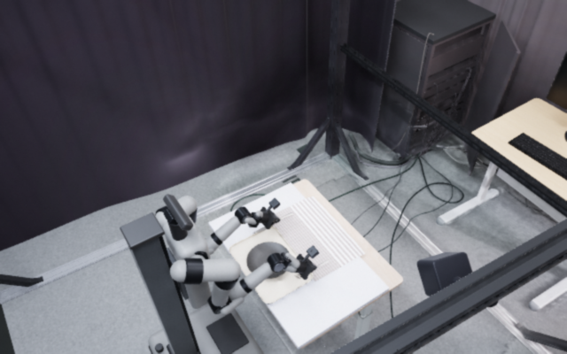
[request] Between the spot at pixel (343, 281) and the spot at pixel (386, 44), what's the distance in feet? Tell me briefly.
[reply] Straight line: 5.3 feet.
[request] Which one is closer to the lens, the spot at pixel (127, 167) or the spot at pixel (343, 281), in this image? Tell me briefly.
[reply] The spot at pixel (343, 281) is in front.
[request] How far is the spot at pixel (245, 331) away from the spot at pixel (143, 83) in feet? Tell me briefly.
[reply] Straight line: 5.1 feet.
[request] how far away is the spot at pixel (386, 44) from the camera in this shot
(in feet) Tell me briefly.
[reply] Roughly 10.2 feet.
